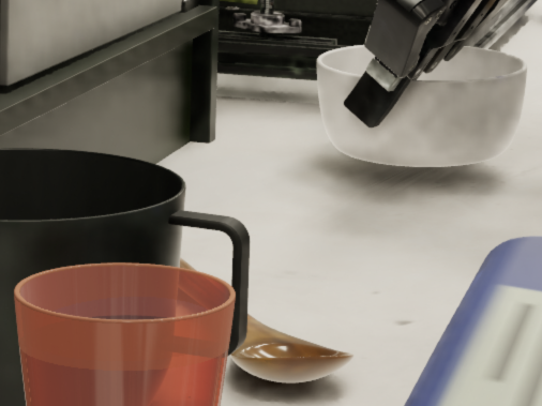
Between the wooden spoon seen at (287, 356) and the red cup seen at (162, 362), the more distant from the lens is the wooden spoon.
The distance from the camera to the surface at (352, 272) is 128.0 cm.
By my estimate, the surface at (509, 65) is 150.6 cm from the camera.
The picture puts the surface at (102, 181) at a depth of 110.6 cm.
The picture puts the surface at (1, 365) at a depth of 100.5 cm.
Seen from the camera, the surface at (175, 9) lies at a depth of 149.9 cm.
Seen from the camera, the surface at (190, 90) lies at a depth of 154.7 cm.
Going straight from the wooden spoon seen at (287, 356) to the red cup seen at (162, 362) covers 22.8 cm.
